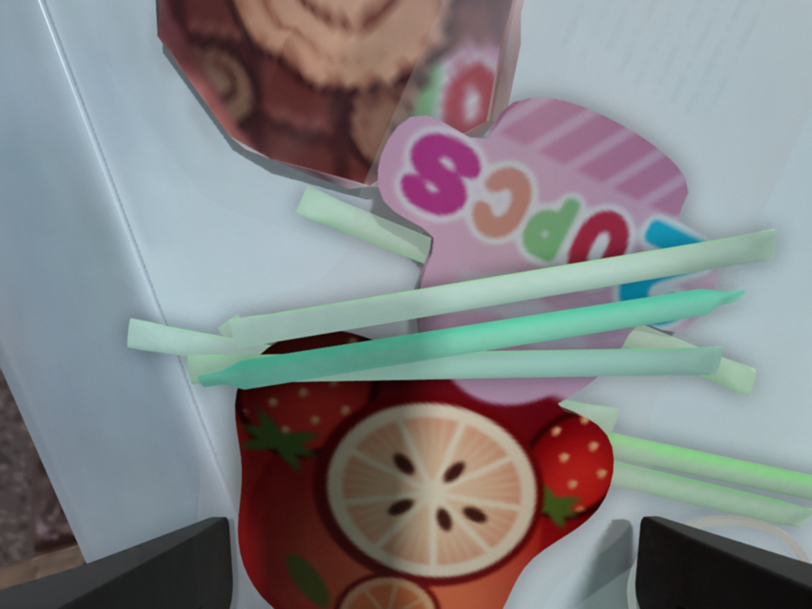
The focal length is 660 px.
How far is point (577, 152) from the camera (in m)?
0.092
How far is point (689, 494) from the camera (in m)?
0.109
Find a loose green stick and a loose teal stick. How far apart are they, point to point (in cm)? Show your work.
Loose green stick: at (472, 299), depth ≈ 9.2 cm
Loose teal stick: at (451, 344), depth ≈ 9.1 cm
Difference in the image plane ≈ 0.7 cm
Depth difference = 9.2 - 9.1 = 0.1 cm
Total distance = √(difference in the image plane² + depth difference²) = √(0.7² + 0.1²) = 0.7 cm
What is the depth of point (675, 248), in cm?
9.3
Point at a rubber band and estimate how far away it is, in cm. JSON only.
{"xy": [738, 521], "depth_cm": 11.3}
